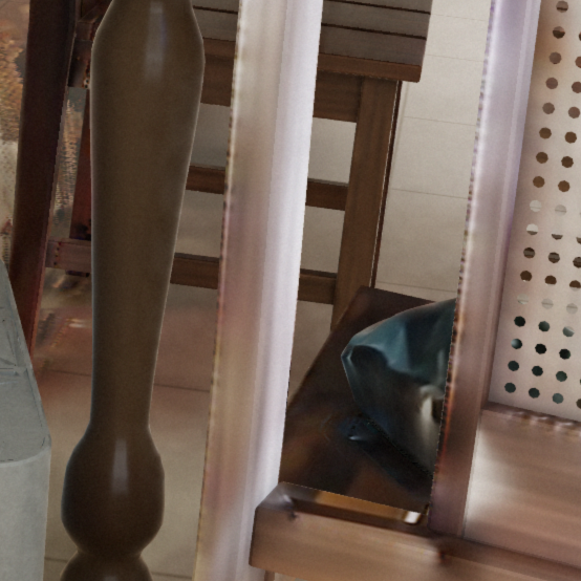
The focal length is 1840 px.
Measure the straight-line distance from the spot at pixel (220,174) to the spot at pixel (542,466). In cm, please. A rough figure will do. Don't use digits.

one hundred fifty-six centimetres

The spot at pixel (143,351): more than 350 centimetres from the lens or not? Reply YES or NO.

NO

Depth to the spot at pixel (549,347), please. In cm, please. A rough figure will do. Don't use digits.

ninety-eight centimetres

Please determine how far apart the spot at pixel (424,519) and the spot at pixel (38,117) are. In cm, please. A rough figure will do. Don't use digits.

one hundred eighteen centimetres

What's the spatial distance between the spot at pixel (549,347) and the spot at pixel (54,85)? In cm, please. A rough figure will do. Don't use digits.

one hundred twenty-four centimetres

